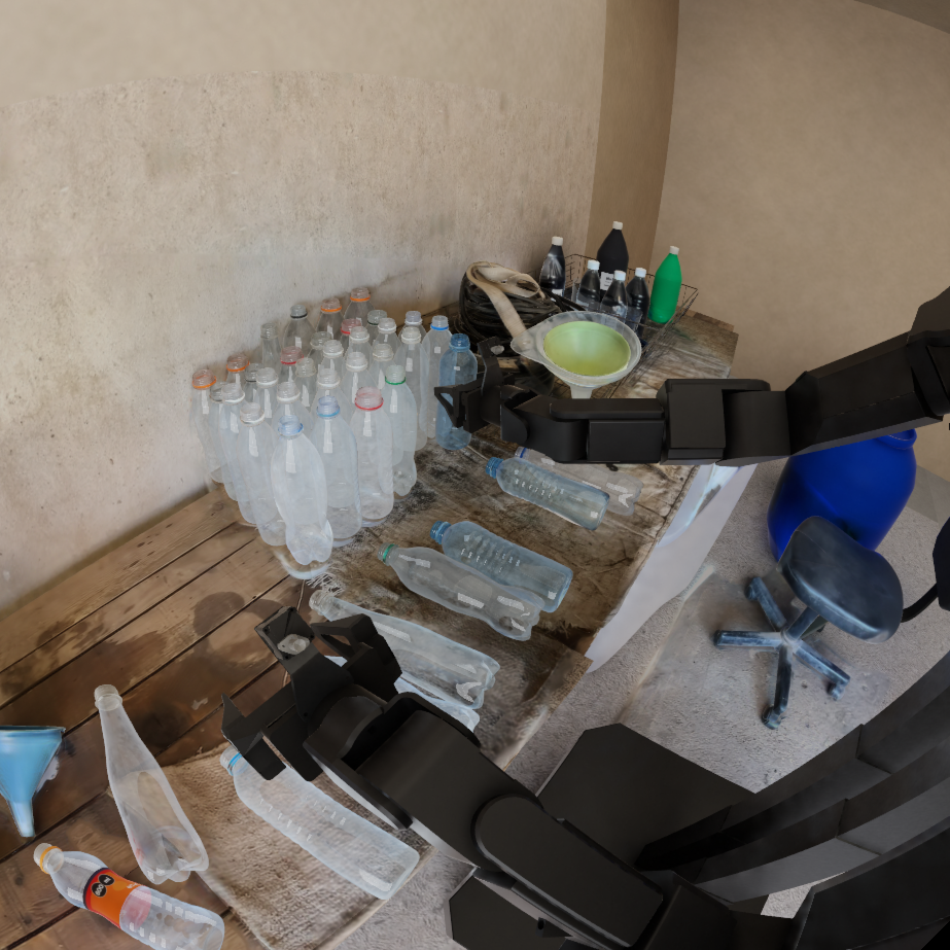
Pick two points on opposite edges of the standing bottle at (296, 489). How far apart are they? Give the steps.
True size ≈ 6.7 cm
Edge pixels: (274, 494), (327, 484)
Size in pixels = √((327 - 274)² + (494 - 484)²) = 54 px
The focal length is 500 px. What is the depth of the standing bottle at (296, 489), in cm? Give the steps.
Depth = focal length × true size / size in pixels = 500 × 6.7 / 54 = 62.0 cm
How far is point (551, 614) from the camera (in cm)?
60.1
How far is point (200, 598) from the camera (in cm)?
60.4
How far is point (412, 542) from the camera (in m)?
0.707
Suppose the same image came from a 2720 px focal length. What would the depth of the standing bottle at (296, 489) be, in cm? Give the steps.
Depth = focal length × true size / size in pixels = 2720 × 6.7 / 54 = 337.5 cm
